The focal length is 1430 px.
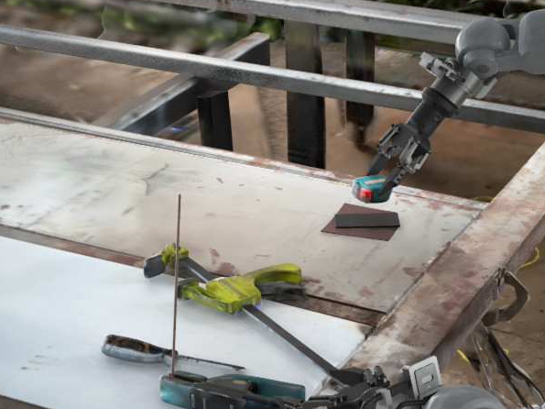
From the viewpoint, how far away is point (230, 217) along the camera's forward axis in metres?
2.521

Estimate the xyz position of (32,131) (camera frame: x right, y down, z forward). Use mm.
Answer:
(-489, -148, 2915)

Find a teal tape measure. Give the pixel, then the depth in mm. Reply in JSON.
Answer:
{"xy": [365, 187], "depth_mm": 2478}

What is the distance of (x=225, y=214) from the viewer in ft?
8.318

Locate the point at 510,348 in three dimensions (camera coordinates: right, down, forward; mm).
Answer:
(651, 394, 3937)

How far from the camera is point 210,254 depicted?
239.8cm

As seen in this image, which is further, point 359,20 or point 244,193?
point 359,20

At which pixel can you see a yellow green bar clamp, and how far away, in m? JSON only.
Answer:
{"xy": [251, 283], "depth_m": 2.232}

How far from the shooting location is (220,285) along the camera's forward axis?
2.225m

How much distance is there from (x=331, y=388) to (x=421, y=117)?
2.095 ft

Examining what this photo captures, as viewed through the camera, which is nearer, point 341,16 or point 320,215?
point 320,215

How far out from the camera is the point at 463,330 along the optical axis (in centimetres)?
220.9

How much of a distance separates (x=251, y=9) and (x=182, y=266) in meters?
1.493

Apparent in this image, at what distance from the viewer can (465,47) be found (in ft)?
8.039

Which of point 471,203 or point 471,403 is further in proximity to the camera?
point 471,203

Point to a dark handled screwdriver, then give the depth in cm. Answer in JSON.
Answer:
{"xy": [123, 347], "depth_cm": 206.4}

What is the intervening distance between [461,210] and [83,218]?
0.666 meters

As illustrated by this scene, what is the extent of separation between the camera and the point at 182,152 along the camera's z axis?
2.789 m

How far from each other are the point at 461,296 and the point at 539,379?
1.640m

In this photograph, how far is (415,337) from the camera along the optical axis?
2.133 metres

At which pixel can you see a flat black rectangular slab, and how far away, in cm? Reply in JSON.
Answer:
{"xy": [375, 221], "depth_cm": 247.4}
